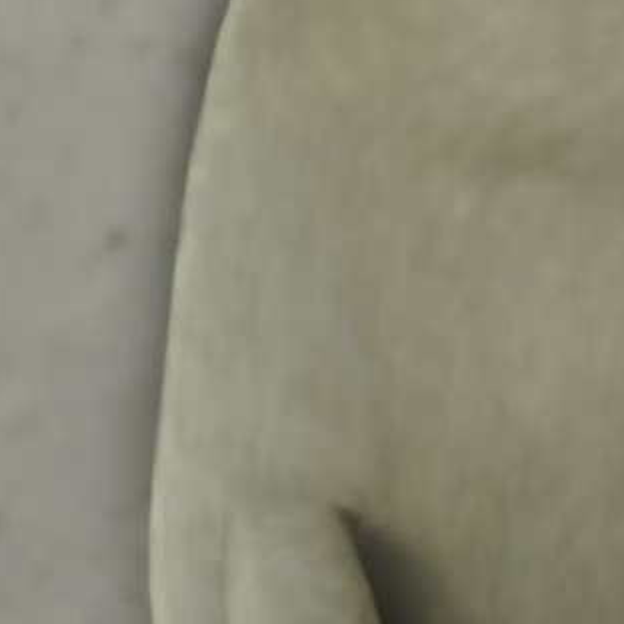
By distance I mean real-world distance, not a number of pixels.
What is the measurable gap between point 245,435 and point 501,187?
27 mm

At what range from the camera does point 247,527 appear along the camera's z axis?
69mm

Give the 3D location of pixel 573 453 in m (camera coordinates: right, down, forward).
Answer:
(0.019, 0.011, 0.075)

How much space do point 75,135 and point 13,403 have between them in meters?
0.026

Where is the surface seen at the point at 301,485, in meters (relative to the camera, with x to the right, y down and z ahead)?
(-0.001, 0.012, 0.071)

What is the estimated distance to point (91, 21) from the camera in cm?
8.2

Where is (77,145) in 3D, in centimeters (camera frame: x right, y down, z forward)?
(-2.1, -1.5, 8.5)

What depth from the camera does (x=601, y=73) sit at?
7.4 centimetres

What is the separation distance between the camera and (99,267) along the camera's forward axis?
0.089 metres

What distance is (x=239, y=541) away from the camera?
68 mm

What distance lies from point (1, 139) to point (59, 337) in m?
0.019

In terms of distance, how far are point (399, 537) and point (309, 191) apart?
0.027 meters

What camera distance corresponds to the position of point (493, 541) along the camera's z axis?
7.5 centimetres

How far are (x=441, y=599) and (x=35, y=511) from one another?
0.138 ft

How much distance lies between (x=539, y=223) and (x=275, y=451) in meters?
0.027

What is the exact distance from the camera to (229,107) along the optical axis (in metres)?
0.076

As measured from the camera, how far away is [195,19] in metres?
0.083

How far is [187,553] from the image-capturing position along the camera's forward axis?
7.4 cm
